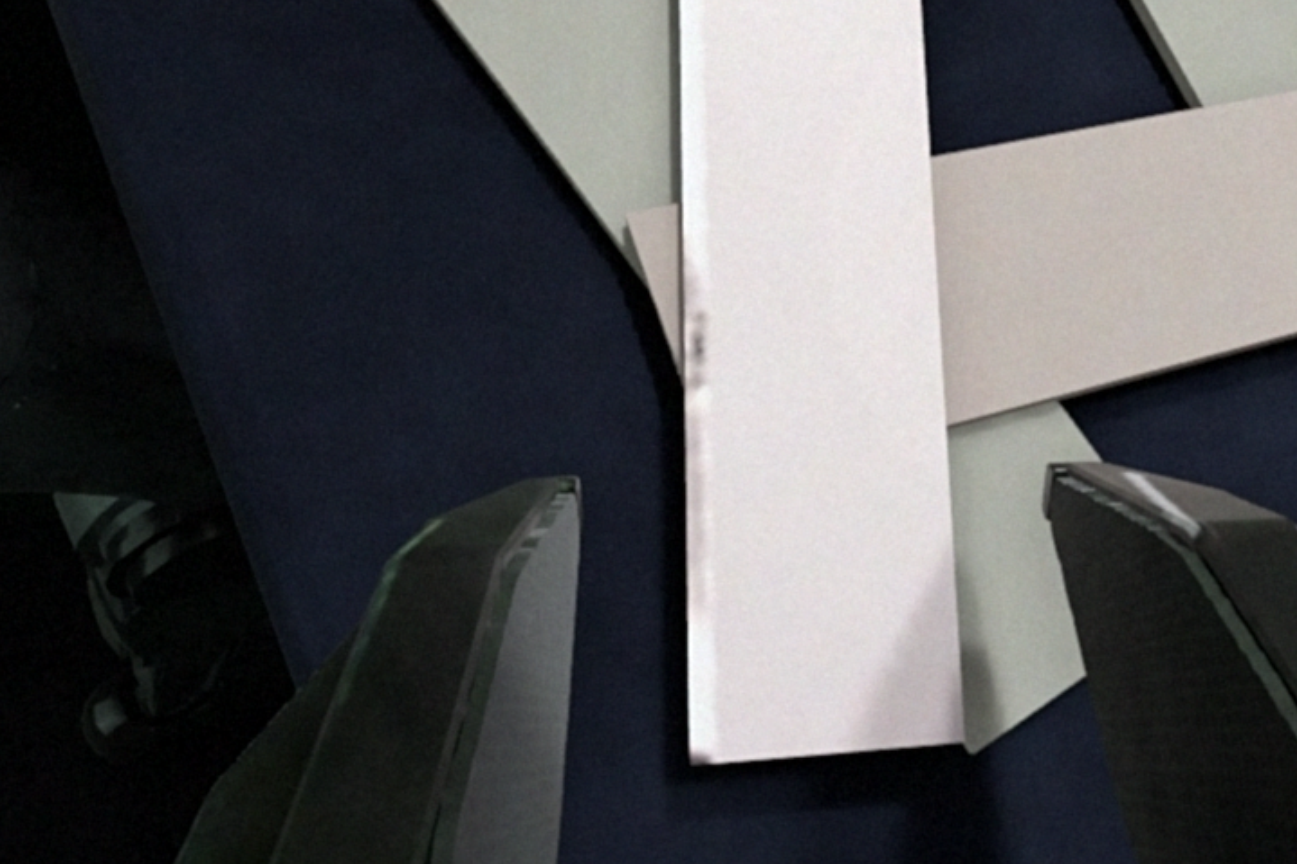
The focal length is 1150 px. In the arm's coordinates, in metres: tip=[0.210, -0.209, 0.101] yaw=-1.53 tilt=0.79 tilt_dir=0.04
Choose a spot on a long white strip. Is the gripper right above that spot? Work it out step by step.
Long white strip: pixel (839, 305)
Spot straight below the gripper: (810, 530)
Gap right in the picture: about 0.004 m
Gap up in the picture: about 0.026 m
Picture right, in the arm's axes = (cos(yaw), sin(yaw)) = (cos(-1.53), sin(-1.53)) = (0.041, -0.999)
Picture up, in the arm's axes = (-sin(yaw), cos(yaw)) = (0.999, 0.041)
Move = gap right * picture right + gap up * picture up = 0.004 * (0.041, -0.999) + 0.026 * (0.999, 0.041) = (0.026, -0.003) m
Target = tip + move = (0.210, -0.209) + (0.026, -0.003) = (0.236, -0.212) m
Length of the move = sqrt(0.026^2 + (-0.003)^2) = 0.026 m
Lined up (within 0.02 m)? 0.026 >= 0.02, so no
